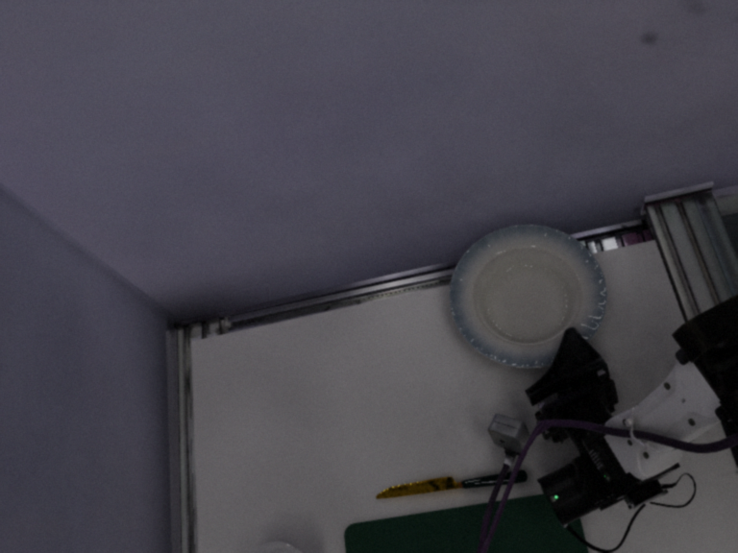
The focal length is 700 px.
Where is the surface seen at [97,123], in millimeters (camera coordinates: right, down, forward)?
(-276, -156, 717)

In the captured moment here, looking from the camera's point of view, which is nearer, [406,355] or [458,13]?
[458,13]

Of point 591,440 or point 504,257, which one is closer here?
point 591,440

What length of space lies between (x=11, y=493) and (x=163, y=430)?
0.346 metres

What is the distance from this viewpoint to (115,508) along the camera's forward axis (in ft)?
2.835

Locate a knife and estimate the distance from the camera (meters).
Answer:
(441, 481), 0.917 meters

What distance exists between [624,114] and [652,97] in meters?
0.037

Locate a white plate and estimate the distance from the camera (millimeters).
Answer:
(519, 320), 980 millimeters

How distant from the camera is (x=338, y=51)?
674 mm

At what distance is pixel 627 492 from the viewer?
70.2cm

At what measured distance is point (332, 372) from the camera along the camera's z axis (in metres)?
1.015

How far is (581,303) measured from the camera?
943 millimetres

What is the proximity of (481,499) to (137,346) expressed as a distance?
1.721 feet

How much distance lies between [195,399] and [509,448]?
465 millimetres

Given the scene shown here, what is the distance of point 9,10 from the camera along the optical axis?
579mm

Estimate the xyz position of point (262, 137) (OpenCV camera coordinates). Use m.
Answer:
(-0.117, -0.153, 0.776)

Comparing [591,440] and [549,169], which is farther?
[549,169]

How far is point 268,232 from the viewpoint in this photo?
964 millimetres

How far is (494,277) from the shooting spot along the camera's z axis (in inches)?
39.77
